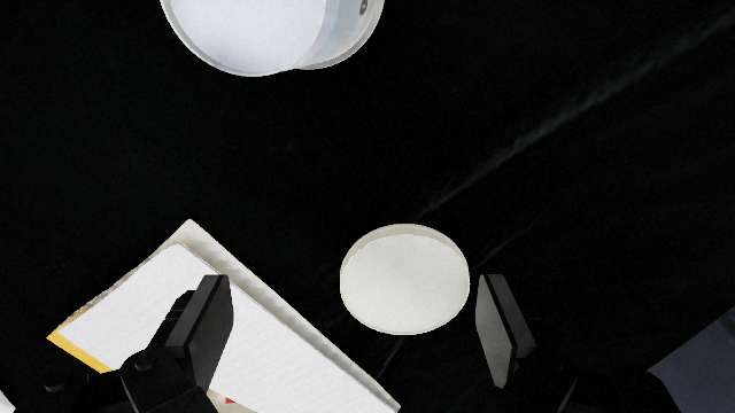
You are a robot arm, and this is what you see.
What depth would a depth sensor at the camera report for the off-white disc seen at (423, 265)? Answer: 27.1 centimeters
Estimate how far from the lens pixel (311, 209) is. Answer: 26.7 centimeters
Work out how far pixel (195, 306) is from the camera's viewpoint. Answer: 13.8 centimeters
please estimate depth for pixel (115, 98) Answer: 23.7 centimeters
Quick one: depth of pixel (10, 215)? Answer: 27.5 centimeters
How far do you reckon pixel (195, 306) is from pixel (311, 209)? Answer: 13.4 centimeters
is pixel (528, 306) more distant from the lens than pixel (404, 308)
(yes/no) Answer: no
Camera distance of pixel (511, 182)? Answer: 25.5 centimeters
